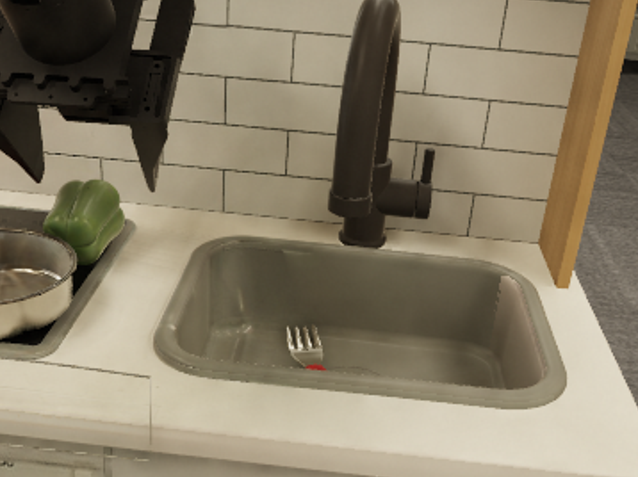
Say how far the silver metal pot @ [34, 269] is from the green toy bell pepper @ [102, 218]. Use a full sentence.
The silver metal pot @ [34, 269] and the green toy bell pepper @ [102, 218] sit about 55 mm from each other.

Checking: how far is the green toy bell pepper @ [102, 218] from my camera right now? Use a full sentence.
The green toy bell pepper @ [102, 218] has a depth from the camera of 549 mm.

If I'm looking through this camera, how far away is the silver metal pot @ [34, 269]? Use a full sentence.
The camera depth at the silver metal pot @ [34, 269] is 537 mm.

Report the depth value at pixel [221, 234]. Use a full sentence.
In camera coordinates, pixel [221, 234] has a depth of 629 mm.

